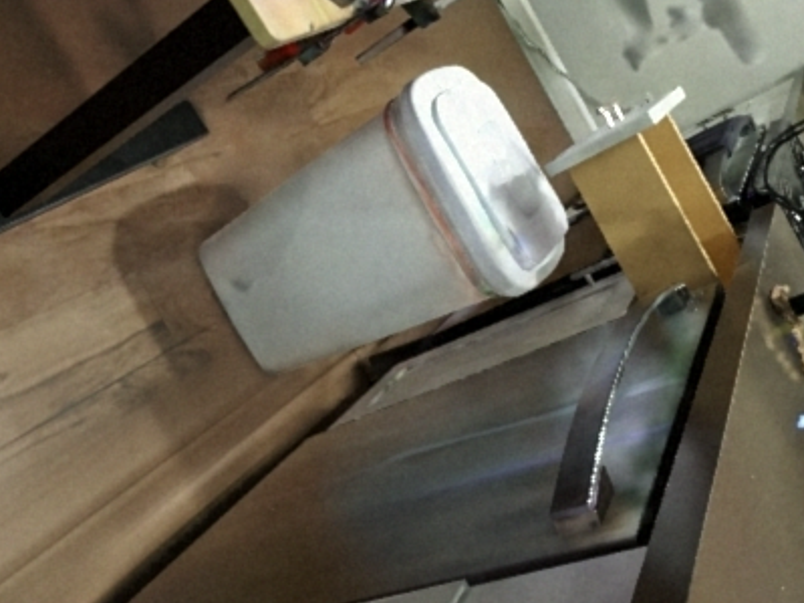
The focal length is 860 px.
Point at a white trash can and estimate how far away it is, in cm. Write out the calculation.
Pixel: (307, 279)
Edge pixels: (234, 326), (529, 149)
Apparent size = √((529 − 234)² + (326 − 149)²) = 344 px
True size ≈ 63.6 cm
Depth = focal length × true size ÷ apparent size = 860 × 63.6 ÷ 344 = 159.0 cm
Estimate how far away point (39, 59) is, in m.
1.545
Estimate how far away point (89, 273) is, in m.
1.430
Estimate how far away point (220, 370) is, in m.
1.564
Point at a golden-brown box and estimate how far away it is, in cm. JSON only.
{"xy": [649, 214], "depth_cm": 119.8}
